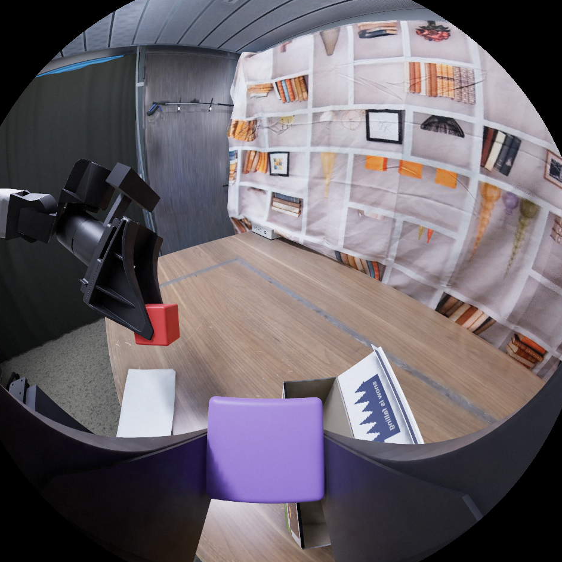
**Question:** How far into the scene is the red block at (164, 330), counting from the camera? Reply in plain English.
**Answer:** Seen from the camera, the red block at (164, 330) lies at a depth of 19cm.

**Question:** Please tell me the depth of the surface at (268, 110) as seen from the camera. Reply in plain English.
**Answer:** From the lens, the surface at (268, 110) is about 66cm away.

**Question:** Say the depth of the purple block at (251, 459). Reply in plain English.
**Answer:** The estimated depth of the purple block at (251, 459) from the camera is 5cm.

